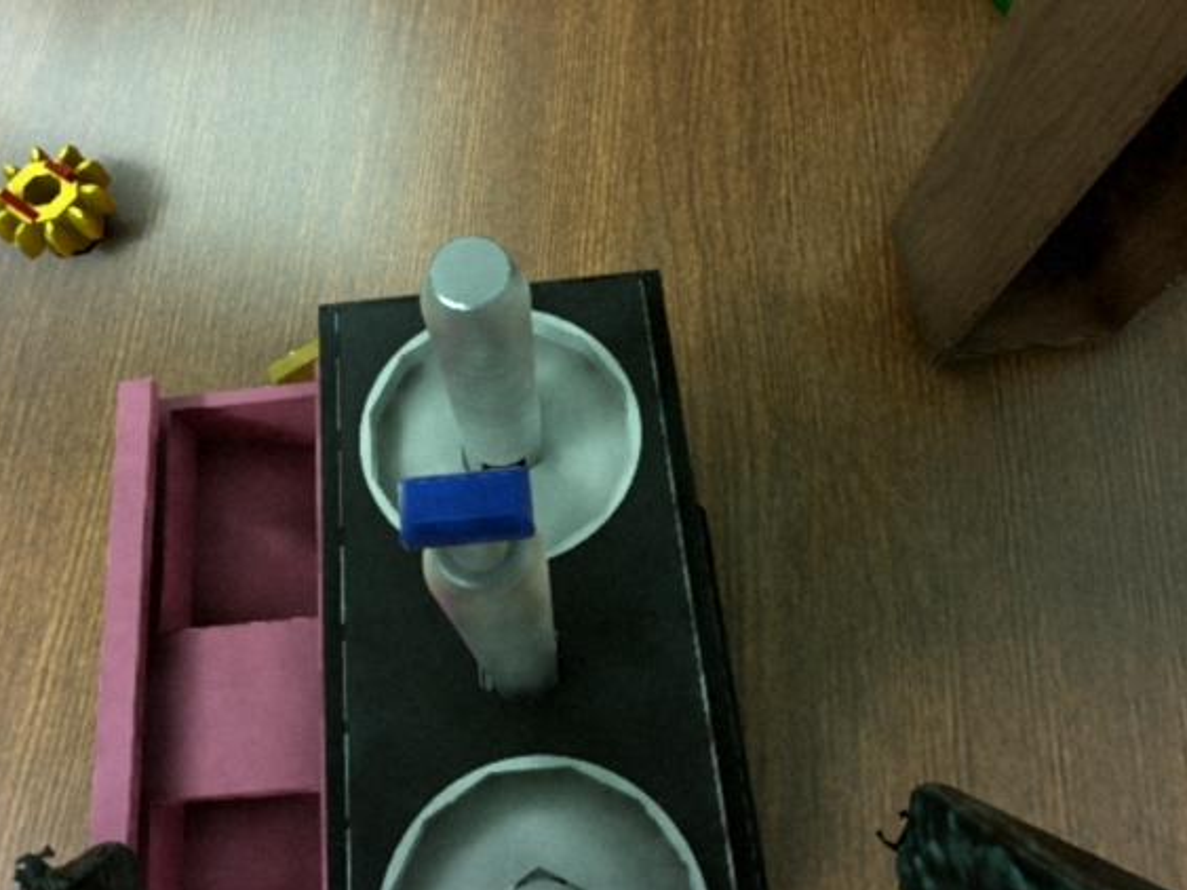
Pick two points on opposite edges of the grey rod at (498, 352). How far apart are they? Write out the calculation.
Physical span ≈ 1.1 cm
Endpoints: (436, 357), (532, 350)
Apparent span = √((532 − 436)² + (357 − 350)²) = 96 px
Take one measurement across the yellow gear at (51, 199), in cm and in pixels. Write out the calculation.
Physical span ≈ 2.9 cm
Endpoints: (51, 160), (51, 252)
Apparent span = 252 − 160 = 92 px
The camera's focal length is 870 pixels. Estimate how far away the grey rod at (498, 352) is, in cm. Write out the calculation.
Distance from the camera = focal length × physical span ÷ apparent span = 870 × 1.1 ÷ 96 = 10.0 cm
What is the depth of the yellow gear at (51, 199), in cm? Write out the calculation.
Distance from the camera = focal length × physical span ÷ apparent span = 870 × 2.9 ÷ 92 = 27.4 cm
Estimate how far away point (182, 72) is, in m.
0.318
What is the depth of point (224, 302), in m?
0.286
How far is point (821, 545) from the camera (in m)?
0.249
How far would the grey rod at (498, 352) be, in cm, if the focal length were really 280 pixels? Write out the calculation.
Distance from the camera = focal length × physical span ÷ apparent span = 280 × 1.1 ÷ 96 = 3.2 cm
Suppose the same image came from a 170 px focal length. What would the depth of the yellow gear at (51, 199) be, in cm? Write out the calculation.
Distance from the camera = focal length × physical span ÷ apparent span = 170 × 2.9 ÷ 92 = 5.4 cm
